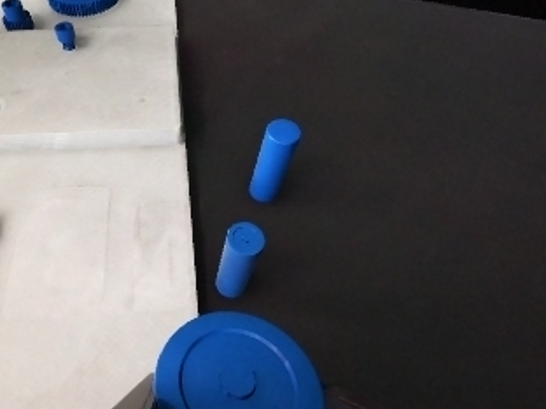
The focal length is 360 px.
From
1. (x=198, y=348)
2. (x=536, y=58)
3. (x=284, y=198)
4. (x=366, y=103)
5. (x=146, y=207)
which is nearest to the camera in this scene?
(x=198, y=348)

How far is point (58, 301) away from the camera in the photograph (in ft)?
0.476

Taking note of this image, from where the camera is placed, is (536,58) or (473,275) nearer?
(473,275)

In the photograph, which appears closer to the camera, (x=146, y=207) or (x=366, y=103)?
(x=146, y=207)

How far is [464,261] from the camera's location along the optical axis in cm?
21.9

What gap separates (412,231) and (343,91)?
0.112 m

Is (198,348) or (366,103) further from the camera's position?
(366,103)

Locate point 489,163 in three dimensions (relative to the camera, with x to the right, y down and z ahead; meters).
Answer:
(0.117, -0.024, 0.263)

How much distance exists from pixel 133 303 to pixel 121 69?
155mm

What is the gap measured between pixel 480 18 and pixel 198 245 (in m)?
0.314

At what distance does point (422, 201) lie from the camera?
23.5cm

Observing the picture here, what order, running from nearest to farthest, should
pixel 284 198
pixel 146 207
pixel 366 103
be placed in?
pixel 146 207 → pixel 284 198 → pixel 366 103

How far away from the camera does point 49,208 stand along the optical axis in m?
0.168

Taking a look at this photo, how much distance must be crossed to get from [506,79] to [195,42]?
8.85 inches

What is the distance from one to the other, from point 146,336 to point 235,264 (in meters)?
0.054

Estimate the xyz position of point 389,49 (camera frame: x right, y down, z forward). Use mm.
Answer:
(77, -119, 314)

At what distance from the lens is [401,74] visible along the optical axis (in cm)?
29.9

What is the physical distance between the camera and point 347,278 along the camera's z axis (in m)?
0.197

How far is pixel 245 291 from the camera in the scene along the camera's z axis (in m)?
0.180

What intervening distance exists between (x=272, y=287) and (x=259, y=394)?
4.45 inches

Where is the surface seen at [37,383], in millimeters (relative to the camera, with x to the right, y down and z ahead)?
(-99, 76, 126)

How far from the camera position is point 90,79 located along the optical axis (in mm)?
207

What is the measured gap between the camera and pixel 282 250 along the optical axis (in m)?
0.197
